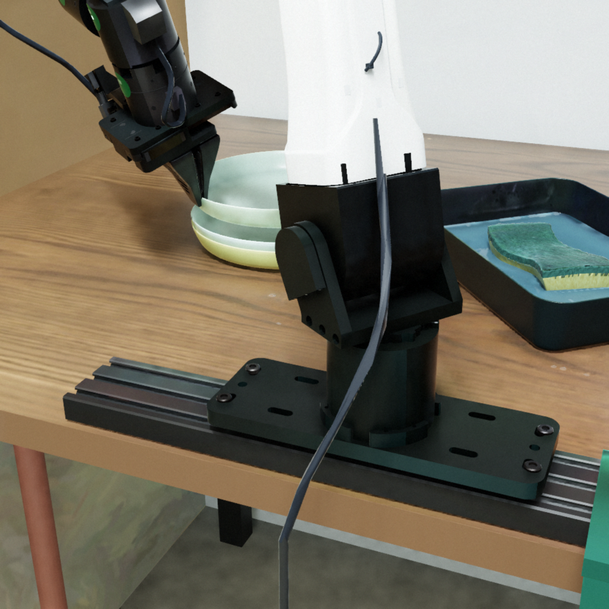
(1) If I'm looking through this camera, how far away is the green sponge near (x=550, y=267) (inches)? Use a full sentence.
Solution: The camera is separated from the green sponge near (x=550, y=267) by 29.6 inches.
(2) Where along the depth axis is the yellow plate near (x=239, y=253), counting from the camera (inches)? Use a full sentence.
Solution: The distance between the lens and the yellow plate near (x=239, y=253) is 32.2 inches.
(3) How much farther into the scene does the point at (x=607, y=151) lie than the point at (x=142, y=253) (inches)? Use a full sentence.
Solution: The distance from the camera to the point at (x=607, y=151) exceeds that to the point at (x=142, y=253) by 11.8 inches.
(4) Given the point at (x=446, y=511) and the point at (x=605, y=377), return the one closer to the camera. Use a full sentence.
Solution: Between the point at (x=446, y=511) and the point at (x=605, y=377), the lens is nearest to the point at (x=446, y=511).
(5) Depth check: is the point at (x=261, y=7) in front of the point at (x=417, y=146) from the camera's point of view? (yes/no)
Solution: no
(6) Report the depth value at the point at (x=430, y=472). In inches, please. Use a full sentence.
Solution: The point at (x=430, y=472) has a depth from the camera of 19.7 inches.
